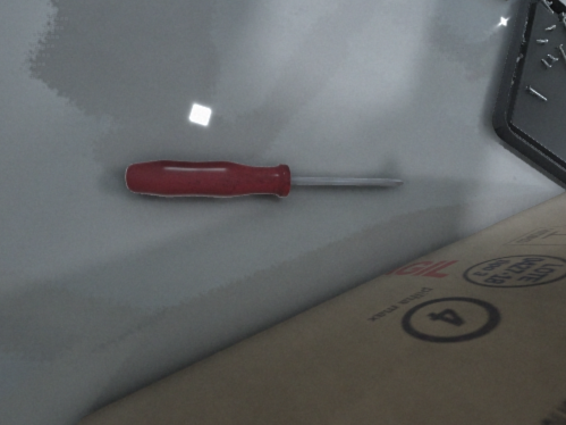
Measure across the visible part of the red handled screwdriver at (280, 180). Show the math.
Physical size ≈ 19.4 cm
Edges: (125, 177), (403, 183)
Size in the image = sqrt((403 - 125)^2 + (183 - 177)^2) = 278 px
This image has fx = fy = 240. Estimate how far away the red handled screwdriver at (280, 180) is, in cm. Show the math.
Distance from the camera = focal length * physical size / size in the image = 240 * 19.4 / 278 = 16.7 cm
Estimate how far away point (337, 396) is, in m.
0.082
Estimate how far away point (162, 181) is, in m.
0.139
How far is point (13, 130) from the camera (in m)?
0.143
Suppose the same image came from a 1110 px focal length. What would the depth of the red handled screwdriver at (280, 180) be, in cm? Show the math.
Distance from the camera = focal length * physical size / size in the image = 1110 * 19.4 / 278 = 77.5 cm
